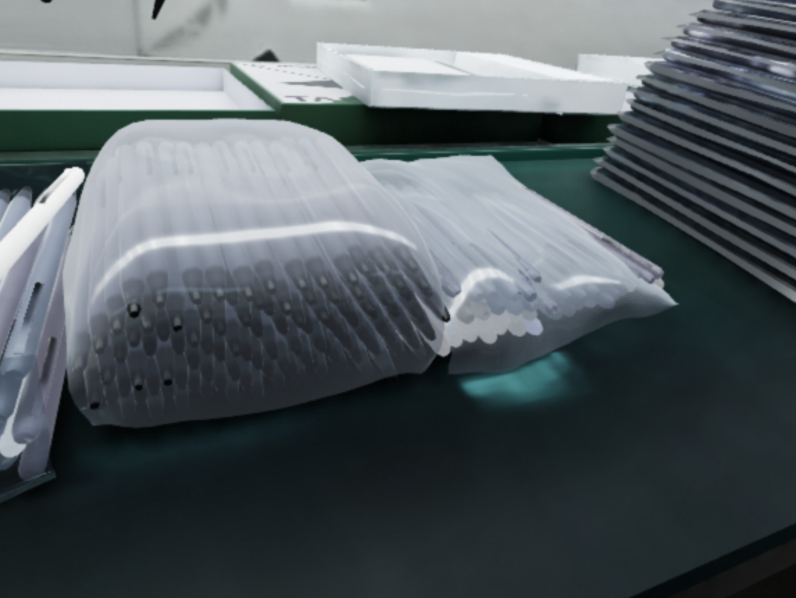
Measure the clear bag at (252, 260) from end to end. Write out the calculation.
True size ≈ 12.7 cm
Endpoints: (62, 284), (423, 239)
Apparent size = √((423 − 62)² + (284 − 239)²) = 364 px
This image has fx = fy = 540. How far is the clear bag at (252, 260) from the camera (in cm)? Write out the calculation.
Distance = focal length × true size ÷ apparent size = 540 × 12.7 ÷ 364 = 18.8 cm
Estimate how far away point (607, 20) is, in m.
0.978
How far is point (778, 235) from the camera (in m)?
0.325
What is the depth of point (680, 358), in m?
0.257
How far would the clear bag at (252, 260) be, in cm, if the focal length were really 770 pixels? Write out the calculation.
Distance = focal length × true size ÷ apparent size = 770 × 12.7 ÷ 364 = 26.9 cm
